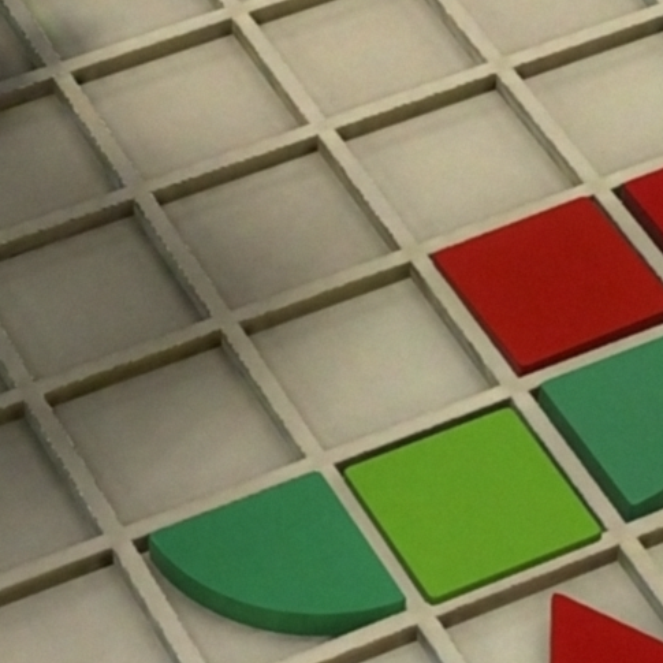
In this image, the depth of the dark green quarter circle at (295, 572) is roughly 457 mm.
In this image, the depth of the red square at (529, 293) is roughly 491 mm.
In this image, the depth of pixel (36, 112) is roughly 525 mm.
In this image, the depth of pixel (397, 163) is roughly 517 mm.
In this image, the depth of pixel (170, 606) is roughly 455 mm.
